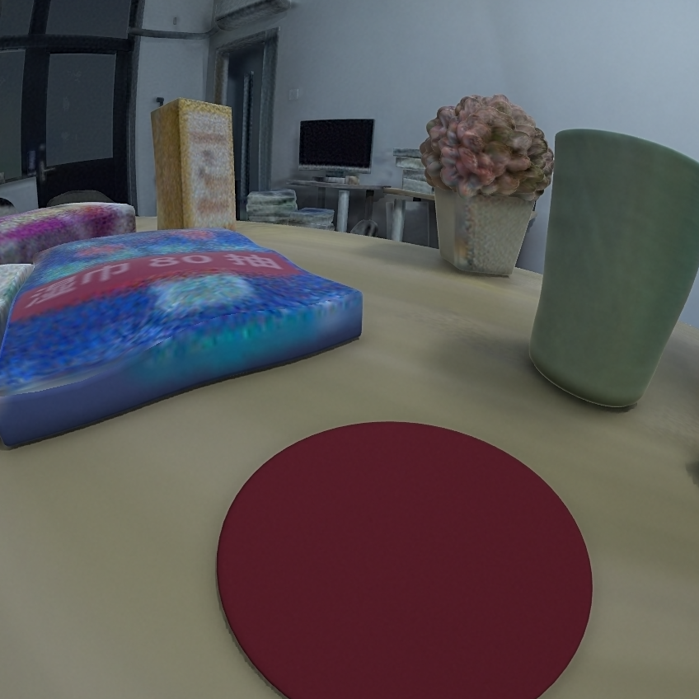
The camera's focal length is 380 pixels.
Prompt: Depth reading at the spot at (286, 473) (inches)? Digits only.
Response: 3.7

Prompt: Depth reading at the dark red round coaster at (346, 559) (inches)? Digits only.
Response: 2.8

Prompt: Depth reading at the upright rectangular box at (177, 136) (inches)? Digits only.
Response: 12.2

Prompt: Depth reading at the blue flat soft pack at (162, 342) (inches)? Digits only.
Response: 4.6

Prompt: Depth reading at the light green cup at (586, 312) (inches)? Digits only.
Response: 5.0

